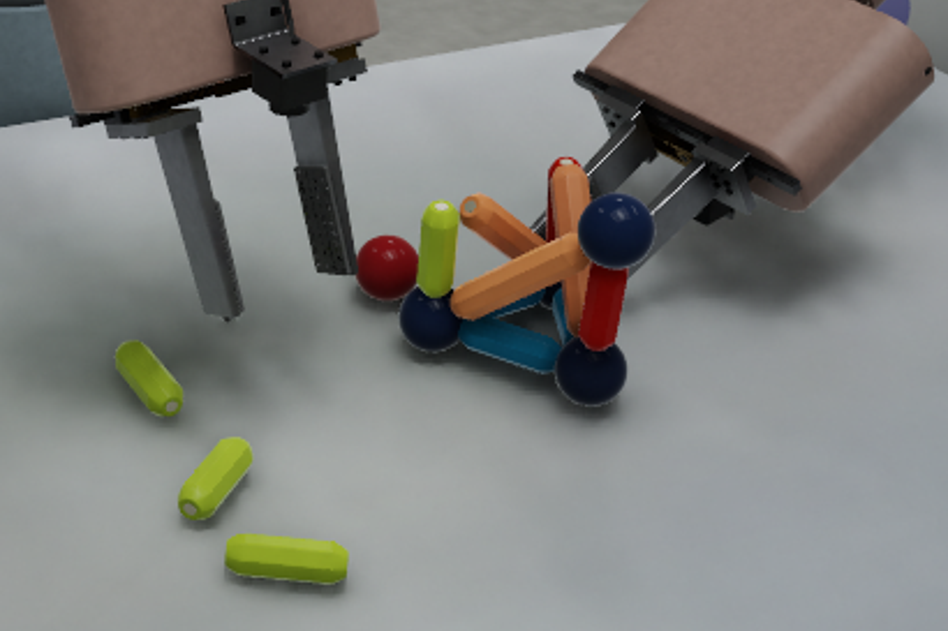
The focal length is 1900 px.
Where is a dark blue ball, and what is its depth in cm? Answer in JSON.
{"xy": [625, 241], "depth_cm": 82.5}
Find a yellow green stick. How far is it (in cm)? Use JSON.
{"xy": [290, 565], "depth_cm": 77.5}
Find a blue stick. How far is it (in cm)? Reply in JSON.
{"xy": [495, 331], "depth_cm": 90.8}
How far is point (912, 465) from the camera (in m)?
0.87
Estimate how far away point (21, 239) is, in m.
1.01
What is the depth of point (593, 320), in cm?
86.6
